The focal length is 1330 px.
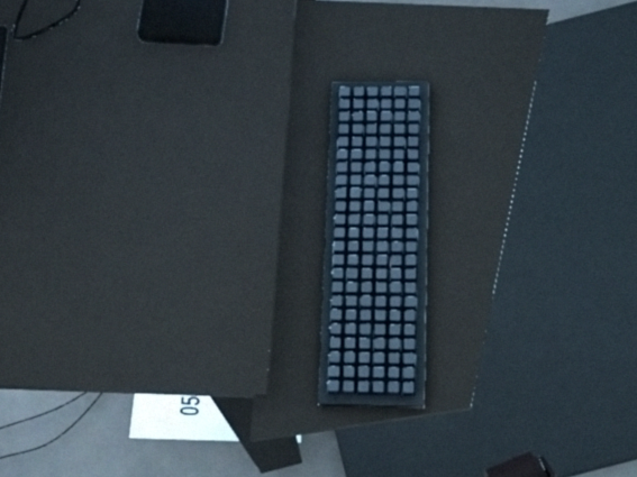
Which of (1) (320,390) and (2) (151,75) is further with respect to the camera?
(2) (151,75)

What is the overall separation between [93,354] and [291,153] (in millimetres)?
393

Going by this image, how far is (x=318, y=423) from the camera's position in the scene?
1702 mm

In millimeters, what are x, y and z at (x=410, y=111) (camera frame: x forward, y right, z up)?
(1825, 126, 174)

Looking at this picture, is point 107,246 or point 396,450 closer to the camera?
point 107,246

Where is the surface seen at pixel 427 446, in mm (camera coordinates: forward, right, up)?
(2569, 211, -402)

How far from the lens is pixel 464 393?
5.576 feet

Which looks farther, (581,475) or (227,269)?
(581,475)

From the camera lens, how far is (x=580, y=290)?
2.654 metres

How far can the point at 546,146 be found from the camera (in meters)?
2.771

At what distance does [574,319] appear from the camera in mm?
2633

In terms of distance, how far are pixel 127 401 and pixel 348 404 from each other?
1073 millimetres

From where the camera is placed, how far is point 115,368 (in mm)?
1684

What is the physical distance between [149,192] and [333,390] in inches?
14.19

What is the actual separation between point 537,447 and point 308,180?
972 mm

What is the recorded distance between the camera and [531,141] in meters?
2.777

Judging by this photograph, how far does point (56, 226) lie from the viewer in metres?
1.762
